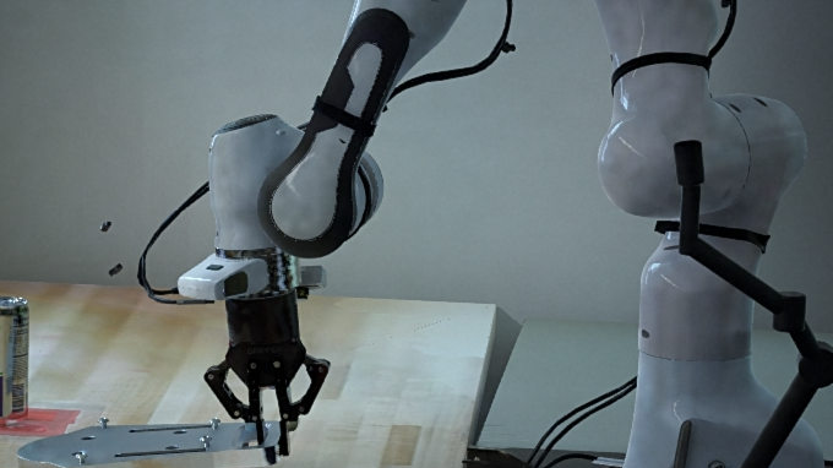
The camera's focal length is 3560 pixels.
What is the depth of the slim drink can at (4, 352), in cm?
398.0
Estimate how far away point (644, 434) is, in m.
3.48
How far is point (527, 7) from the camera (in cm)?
463.4
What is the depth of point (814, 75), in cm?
461.6
